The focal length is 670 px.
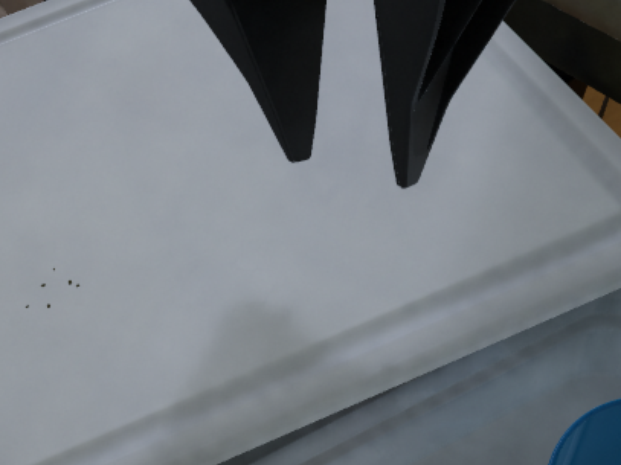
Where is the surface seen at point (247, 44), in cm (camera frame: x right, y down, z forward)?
(-1.8, -5.3, 19.2)

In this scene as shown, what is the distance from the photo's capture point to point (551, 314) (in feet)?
0.83

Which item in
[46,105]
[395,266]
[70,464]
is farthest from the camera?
[46,105]

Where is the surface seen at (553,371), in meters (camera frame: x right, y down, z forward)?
(0.103, 0.059, 0.296)

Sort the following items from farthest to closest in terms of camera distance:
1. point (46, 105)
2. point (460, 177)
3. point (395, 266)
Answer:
point (46, 105) > point (460, 177) > point (395, 266)

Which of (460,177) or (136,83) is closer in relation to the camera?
(460,177)

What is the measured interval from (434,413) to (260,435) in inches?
3.38

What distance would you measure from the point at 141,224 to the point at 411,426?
0.465ft

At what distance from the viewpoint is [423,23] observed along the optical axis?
0.16m

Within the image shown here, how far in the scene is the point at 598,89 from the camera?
1.916 ft

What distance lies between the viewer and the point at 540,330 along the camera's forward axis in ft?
0.97

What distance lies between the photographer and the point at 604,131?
29.1 centimetres

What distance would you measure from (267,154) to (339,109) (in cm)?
4.0

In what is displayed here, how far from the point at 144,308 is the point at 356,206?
3.77 inches

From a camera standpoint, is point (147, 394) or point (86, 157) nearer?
point (147, 394)

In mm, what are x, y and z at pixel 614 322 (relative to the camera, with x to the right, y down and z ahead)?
(128, 39, 298)

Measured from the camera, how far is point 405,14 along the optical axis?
15.7 centimetres

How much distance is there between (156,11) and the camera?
1.198ft

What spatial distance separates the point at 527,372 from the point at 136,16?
26.7cm

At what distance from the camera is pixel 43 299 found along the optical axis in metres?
0.27

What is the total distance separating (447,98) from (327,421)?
137 mm

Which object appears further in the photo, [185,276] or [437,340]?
[185,276]

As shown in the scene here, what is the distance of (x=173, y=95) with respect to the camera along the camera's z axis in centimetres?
32.7
